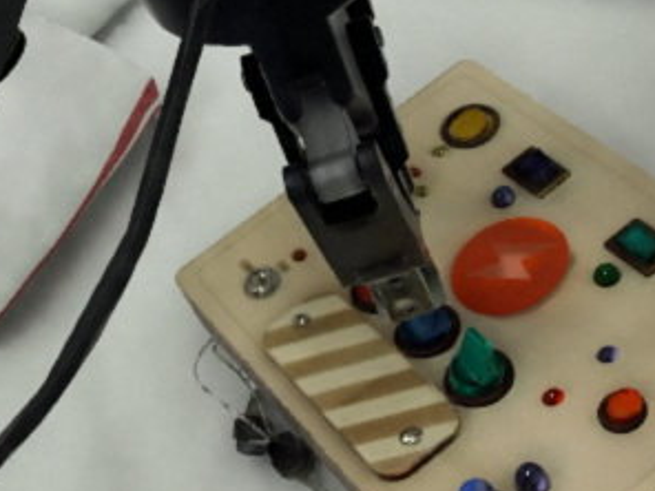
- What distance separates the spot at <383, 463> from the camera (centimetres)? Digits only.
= 43.6
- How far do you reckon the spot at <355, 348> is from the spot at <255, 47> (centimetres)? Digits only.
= 15.1
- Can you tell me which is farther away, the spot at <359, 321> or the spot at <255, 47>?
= spot at <359, 321>
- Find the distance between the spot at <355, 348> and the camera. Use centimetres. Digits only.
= 46.9
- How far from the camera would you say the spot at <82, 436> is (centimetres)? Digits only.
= 53.0
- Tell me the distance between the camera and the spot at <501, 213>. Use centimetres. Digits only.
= 49.4
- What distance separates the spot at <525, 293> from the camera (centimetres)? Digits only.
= 46.8
